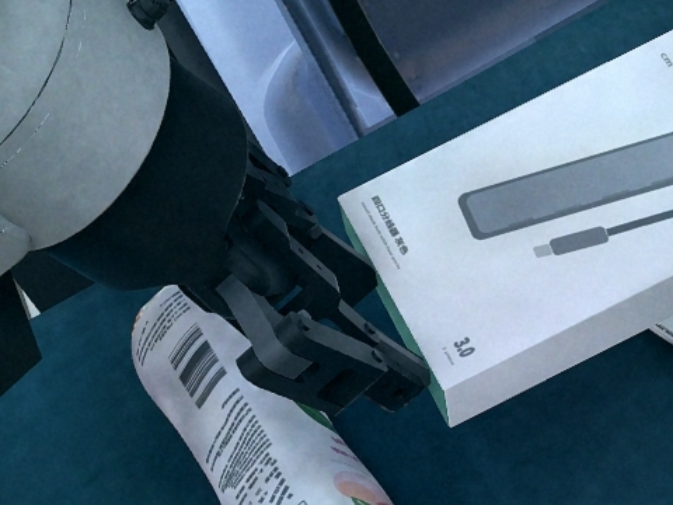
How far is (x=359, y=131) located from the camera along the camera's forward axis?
1.298m

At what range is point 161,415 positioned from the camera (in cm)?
101.3

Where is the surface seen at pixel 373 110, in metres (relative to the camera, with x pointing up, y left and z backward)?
(0.080, -0.021, -1.295)

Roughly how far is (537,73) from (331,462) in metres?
0.244

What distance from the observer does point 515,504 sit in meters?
0.923

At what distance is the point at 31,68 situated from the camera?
2.187 feet

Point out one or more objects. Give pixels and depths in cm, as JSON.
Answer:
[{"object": "white usb hub box", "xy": [481, 298], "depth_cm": 83.2}]

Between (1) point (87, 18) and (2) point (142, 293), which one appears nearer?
(1) point (87, 18)

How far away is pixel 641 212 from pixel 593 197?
21 millimetres

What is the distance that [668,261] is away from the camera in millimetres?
817

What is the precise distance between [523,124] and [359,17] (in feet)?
0.795

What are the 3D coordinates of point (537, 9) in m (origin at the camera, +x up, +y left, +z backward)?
(0.136, -0.112, -1.289)

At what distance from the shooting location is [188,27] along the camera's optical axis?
1345 mm

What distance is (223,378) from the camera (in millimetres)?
938

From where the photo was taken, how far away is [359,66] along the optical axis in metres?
1.292

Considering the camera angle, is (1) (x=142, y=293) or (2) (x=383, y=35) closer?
(1) (x=142, y=293)

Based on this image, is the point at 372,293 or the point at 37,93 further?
the point at 372,293

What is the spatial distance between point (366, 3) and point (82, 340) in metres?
0.292
